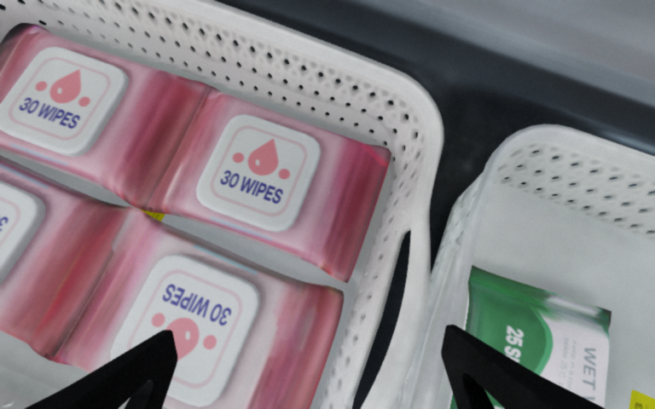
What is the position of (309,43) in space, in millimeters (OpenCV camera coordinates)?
(-11, -95, 171)

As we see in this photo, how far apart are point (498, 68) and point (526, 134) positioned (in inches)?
5.03

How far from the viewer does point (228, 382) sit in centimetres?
16.1

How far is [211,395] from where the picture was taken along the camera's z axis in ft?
0.511

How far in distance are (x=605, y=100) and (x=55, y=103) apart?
16.54 inches

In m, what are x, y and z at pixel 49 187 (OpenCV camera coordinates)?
(-0.178, -0.011, 0.186)

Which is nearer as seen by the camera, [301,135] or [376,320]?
[376,320]

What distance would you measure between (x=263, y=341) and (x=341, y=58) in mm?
171

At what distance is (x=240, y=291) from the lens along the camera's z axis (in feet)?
0.554

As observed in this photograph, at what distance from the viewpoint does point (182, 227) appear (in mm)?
204

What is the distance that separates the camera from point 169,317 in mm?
164

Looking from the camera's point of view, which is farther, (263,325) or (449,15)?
(449,15)

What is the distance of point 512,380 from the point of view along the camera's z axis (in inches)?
2.74

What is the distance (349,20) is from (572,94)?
0.661 feet

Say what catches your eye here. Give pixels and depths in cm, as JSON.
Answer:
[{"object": "pink wipe packet", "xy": [57, 123], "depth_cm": 18.9}]

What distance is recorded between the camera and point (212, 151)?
192 mm

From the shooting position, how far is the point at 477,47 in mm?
254
